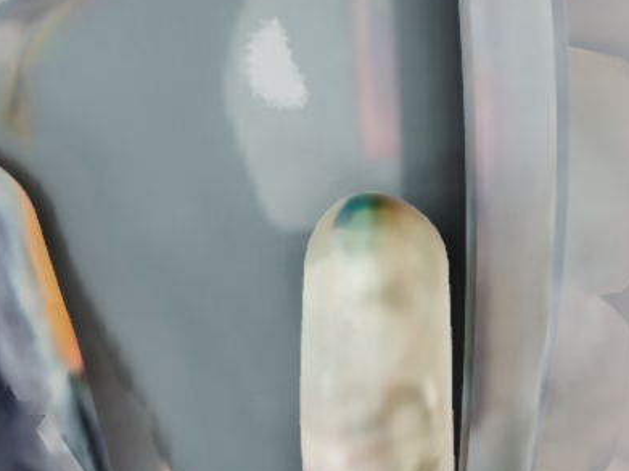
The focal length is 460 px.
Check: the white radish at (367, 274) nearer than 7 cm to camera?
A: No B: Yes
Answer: A: No
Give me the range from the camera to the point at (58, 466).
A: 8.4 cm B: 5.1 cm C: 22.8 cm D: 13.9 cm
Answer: D: 13.9 cm
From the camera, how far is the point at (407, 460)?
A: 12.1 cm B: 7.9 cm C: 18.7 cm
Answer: A: 12.1 cm
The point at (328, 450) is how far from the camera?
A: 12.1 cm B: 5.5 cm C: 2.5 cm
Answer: A: 12.1 cm
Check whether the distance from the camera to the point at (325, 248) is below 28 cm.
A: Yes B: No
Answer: A: Yes
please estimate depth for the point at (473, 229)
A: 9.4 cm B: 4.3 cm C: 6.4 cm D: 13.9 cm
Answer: D: 13.9 cm
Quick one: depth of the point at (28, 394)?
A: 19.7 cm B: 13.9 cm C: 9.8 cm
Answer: B: 13.9 cm
